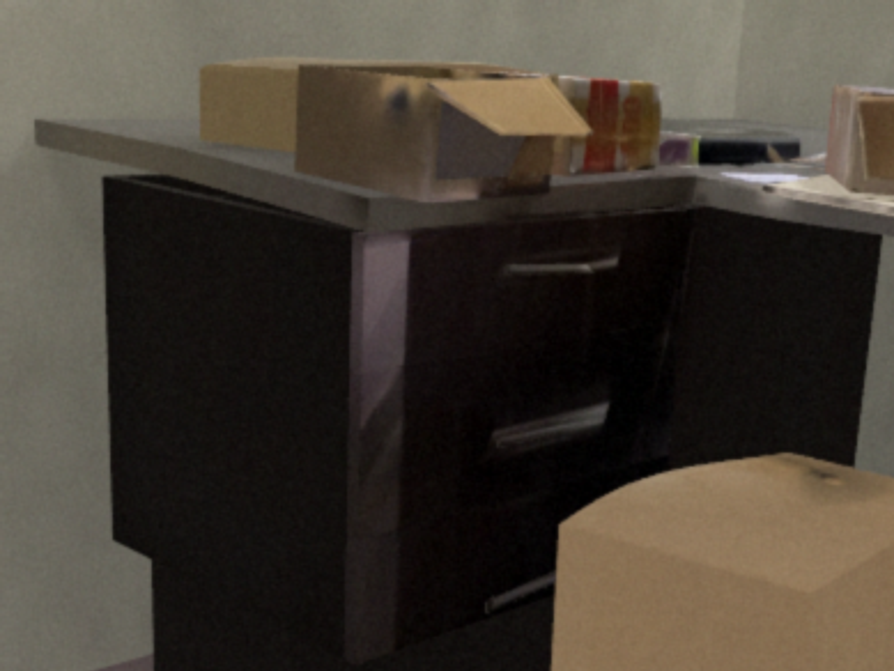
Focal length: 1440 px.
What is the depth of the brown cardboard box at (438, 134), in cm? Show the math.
Physical span ~ 26.2 cm
Opposite edges: (297, 131), (562, 137)
Span in the image = sqrt((562 - 297)**2 + (137 - 131)**2) = 265 px
Depth = focal length * physical span / span in the image = 1440 * 26.2 / 265 = 142.4 cm
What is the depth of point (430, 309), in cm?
141.8
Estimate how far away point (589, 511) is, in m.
1.410
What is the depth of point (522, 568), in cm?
161.5
